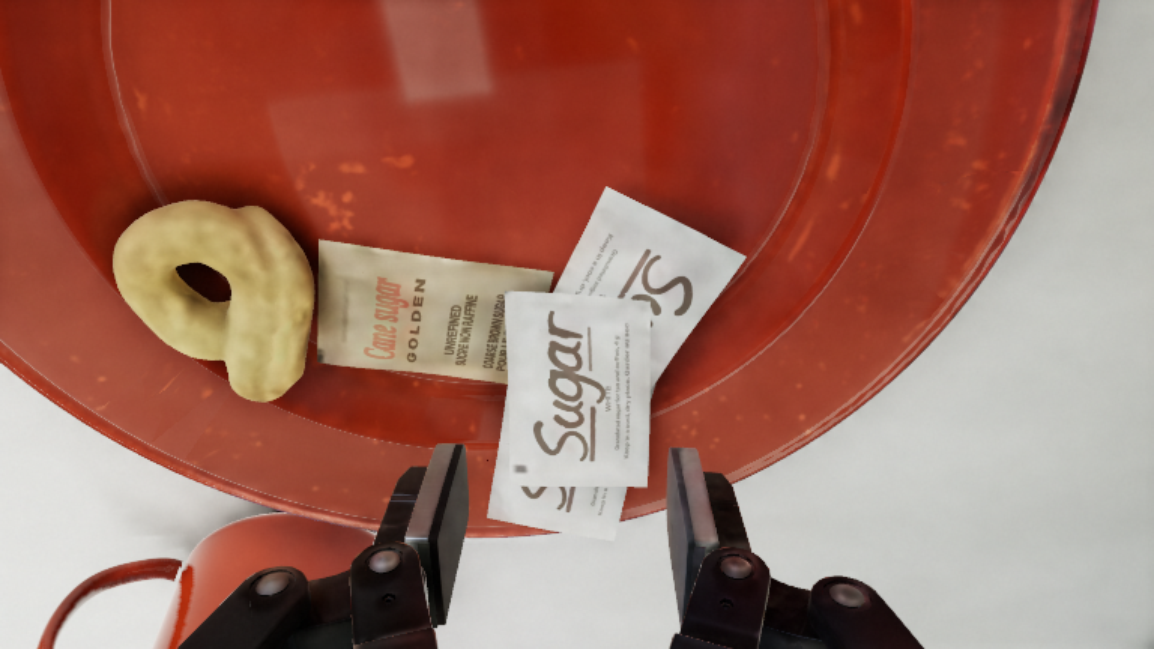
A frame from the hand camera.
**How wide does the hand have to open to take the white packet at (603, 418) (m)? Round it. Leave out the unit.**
0.04

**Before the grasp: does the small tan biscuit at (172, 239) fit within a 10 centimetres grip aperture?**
yes

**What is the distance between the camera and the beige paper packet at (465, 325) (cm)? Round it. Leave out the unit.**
21

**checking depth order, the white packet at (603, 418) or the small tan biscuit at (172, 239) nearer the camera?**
small tan biscuit

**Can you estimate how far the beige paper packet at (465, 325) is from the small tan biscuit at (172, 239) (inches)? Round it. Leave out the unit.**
3

